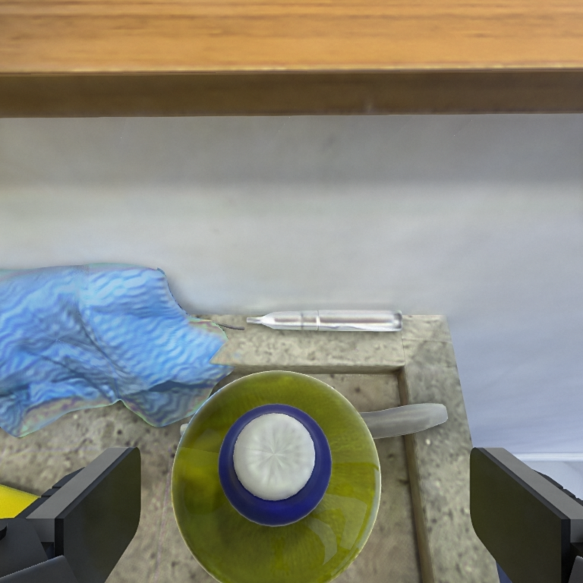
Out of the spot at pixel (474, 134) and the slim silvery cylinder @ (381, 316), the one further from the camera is the slim silvery cylinder @ (381, 316).
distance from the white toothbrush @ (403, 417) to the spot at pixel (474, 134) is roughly 180 mm
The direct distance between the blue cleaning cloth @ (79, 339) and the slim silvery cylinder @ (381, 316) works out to 203 mm.
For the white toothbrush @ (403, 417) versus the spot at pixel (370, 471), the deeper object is the white toothbrush @ (403, 417).
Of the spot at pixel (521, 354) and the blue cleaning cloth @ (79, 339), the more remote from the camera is the spot at pixel (521, 354).
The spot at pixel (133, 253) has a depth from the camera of 244 mm.
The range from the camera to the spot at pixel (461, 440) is 277 mm.
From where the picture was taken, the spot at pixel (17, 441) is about 294 mm away.
